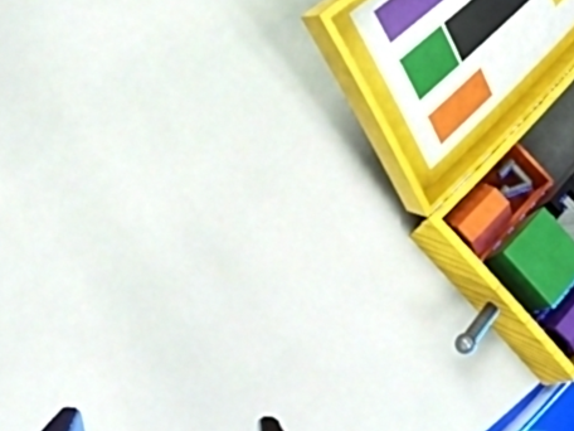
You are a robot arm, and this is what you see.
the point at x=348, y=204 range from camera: 23.5 centimeters
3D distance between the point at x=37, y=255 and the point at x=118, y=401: 5.8 centimeters
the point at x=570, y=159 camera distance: 24.4 centimeters
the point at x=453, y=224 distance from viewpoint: 21.5 centimeters
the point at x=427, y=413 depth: 21.7 centimeters
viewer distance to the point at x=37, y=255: 21.8 centimeters
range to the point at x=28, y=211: 22.2 centimeters
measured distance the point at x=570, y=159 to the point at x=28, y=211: 20.6 centimeters
